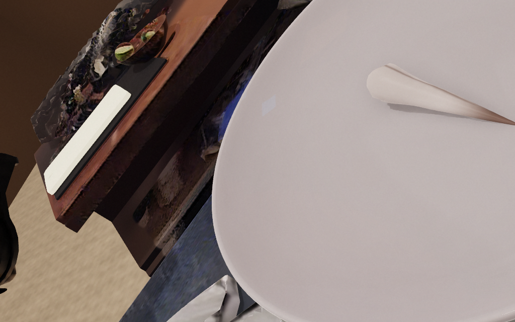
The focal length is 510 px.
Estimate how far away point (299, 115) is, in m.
0.391
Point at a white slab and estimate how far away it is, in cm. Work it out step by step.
Pixel: (67, 153)
Opposite edges: (46, 186), (123, 88)
Span in pixels = sqrt((123 - 46)^2 + (186 - 88)^2) = 125 px
Real span: about 34.4 cm
Distance from the camera = focal length * real span / span in pixels = 510 * 34.4 / 125 = 140.4 cm
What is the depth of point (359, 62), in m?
0.389
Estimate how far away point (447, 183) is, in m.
0.276
